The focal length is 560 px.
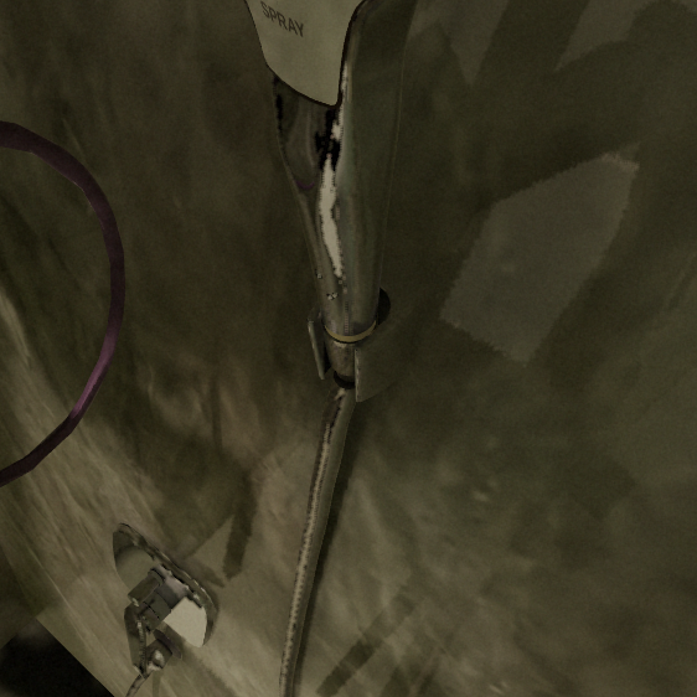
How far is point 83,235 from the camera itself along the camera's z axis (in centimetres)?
36.4

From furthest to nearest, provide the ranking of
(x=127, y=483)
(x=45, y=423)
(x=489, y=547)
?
1. (x=45, y=423)
2. (x=127, y=483)
3. (x=489, y=547)

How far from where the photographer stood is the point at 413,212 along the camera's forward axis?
23.9 cm

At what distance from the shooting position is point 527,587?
30.8cm

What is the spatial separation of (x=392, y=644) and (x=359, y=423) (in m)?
0.212

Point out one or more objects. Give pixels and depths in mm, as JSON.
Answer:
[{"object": "shower mixer valve", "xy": [135, 559], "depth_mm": 611}, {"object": "shower hose", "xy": [319, 512], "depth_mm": 338}]

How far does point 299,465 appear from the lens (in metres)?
0.363

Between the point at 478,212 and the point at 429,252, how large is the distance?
0.083 ft

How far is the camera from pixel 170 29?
0.256 m

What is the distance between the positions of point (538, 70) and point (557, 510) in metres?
0.183

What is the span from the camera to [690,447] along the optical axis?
0.750 feet

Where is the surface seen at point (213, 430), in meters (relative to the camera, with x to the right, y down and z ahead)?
(-0.102, 0.063, 0.398)

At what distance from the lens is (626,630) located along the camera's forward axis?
0.940 feet

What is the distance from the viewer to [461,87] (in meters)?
0.210

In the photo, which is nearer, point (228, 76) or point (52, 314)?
point (228, 76)

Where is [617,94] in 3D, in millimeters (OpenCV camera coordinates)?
(75, -71, 191)

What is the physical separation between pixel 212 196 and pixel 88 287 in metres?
0.162

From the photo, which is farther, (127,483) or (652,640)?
(127,483)
